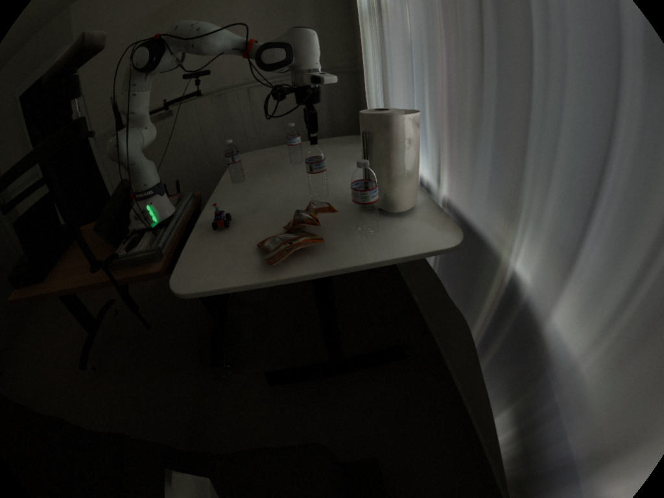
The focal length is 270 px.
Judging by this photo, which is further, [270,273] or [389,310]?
[389,310]

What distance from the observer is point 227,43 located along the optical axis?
59.3 cm

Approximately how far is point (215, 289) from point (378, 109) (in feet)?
2.051

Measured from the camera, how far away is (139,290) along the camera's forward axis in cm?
172.3

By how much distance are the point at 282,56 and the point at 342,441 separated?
4.323ft

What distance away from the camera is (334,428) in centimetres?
92.7

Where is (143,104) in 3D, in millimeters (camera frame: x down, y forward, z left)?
(-487, 656, 633)

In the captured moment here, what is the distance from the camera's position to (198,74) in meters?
1.094

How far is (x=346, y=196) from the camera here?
2.871 ft

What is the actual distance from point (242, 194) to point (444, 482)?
53.84 inches

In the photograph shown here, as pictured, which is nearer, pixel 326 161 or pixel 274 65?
pixel 274 65

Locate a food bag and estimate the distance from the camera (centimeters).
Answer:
(273, 249), 63.7 centimeters

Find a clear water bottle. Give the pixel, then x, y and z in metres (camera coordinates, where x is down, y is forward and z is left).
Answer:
(317,166), at (-0.250, 0.792, 0.044)

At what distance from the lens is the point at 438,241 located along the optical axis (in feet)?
2.087

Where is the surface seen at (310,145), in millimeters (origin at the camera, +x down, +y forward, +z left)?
(-312, 770, 64)

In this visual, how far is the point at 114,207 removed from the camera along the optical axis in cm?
90.3

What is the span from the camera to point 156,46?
494 mm

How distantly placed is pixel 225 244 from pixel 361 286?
1000mm

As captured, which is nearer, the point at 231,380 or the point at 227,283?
the point at 227,283
